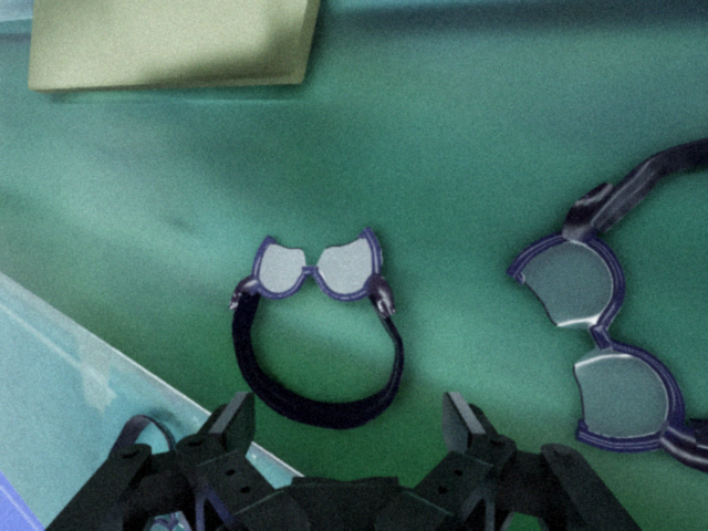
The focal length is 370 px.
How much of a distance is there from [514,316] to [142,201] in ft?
1.36

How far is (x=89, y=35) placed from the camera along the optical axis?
429 millimetres

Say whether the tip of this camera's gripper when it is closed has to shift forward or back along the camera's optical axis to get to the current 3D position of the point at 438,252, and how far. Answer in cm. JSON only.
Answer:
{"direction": "forward", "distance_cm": 8.8}

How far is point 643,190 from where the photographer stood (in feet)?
0.65

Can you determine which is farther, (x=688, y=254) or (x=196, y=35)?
(x=196, y=35)

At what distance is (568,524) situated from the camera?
0.10 meters

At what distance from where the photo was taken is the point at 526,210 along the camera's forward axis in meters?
0.23

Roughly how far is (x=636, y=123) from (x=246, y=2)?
300mm

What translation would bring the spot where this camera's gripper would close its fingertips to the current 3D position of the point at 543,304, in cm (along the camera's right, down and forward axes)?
(11.6, -4.3, 4.8)

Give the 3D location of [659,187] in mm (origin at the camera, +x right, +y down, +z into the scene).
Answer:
(166, -42, 203)

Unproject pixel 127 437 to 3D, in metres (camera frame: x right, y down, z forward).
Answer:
(-0.269, 0.204, 0.445)

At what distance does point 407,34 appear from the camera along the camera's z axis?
27.0cm

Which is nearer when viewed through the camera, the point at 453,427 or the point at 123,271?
the point at 453,427

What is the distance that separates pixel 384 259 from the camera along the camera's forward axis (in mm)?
284

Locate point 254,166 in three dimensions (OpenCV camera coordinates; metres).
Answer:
(-0.092, -0.092, 0.346)

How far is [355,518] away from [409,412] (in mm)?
195

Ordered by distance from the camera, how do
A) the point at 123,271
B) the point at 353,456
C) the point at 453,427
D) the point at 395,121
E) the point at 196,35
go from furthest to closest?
the point at 123,271, the point at 196,35, the point at 353,456, the point at 395,121, the point at 453,427

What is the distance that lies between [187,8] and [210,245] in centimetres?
21.9

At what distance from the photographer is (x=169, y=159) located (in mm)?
407

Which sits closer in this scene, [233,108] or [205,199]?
[233,108]

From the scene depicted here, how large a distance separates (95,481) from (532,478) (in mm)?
129

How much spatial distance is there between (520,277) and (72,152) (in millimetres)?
583

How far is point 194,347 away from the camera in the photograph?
1.300 feet

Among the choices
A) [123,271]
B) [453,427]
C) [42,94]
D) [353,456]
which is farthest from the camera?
[42,94]

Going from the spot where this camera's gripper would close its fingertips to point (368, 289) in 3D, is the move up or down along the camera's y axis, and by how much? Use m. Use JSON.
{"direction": "up", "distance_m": 0.049}

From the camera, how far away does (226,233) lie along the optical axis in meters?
0.37

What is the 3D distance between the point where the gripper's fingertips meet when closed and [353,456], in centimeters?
15.5
